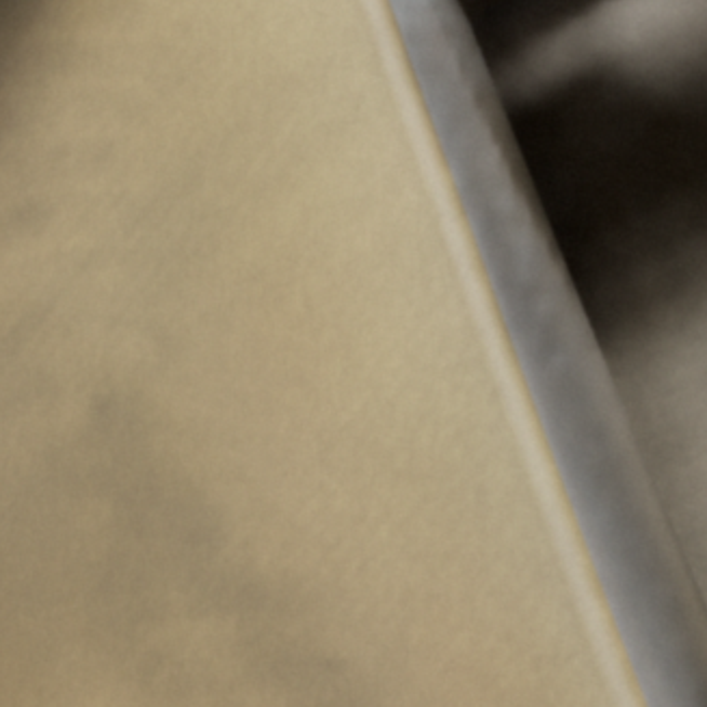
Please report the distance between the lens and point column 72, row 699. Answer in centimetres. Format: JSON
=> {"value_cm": 72.0}
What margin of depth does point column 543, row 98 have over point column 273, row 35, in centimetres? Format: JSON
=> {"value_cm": 11.9}
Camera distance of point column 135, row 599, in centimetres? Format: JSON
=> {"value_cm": 71.0}
